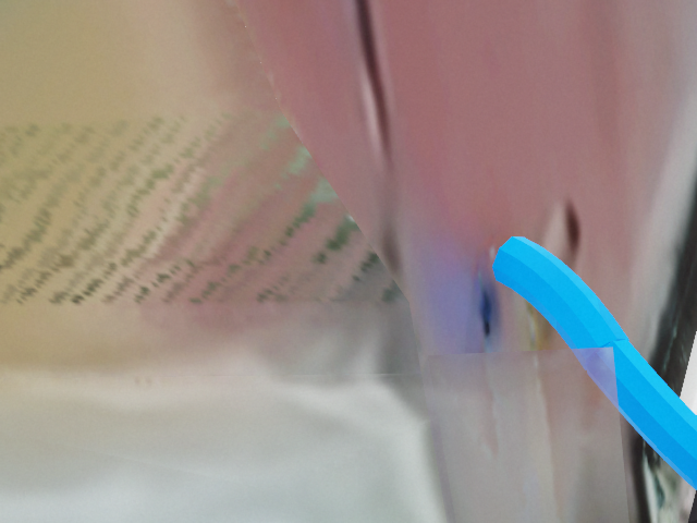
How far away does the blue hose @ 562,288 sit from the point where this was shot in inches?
The depth is 16.6in.
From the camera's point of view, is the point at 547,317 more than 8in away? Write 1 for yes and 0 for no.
1
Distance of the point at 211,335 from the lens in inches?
It's about 17.1in away.
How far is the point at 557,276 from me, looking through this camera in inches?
The point at 557,276 sits about 16.7in away.
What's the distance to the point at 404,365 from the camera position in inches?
Somewhere near 16.3in.
